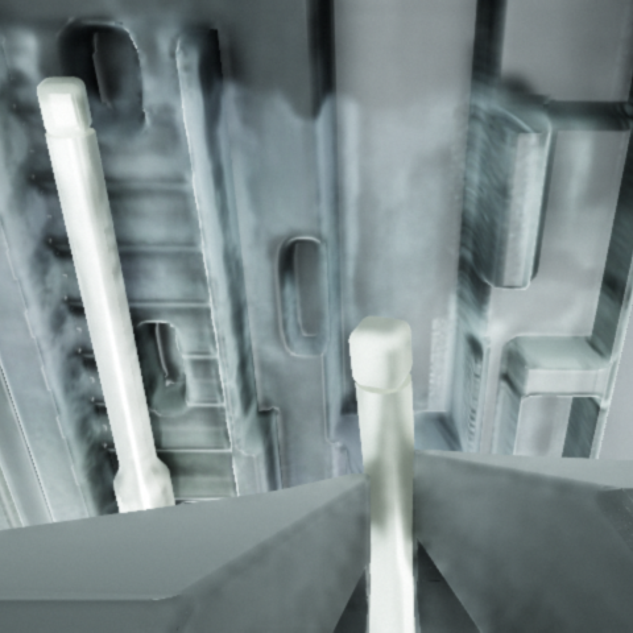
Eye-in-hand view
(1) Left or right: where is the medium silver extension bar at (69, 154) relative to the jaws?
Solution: left
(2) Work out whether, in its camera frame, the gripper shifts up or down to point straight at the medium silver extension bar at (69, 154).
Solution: up
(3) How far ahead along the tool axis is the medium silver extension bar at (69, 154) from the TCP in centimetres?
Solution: 2.2 cm
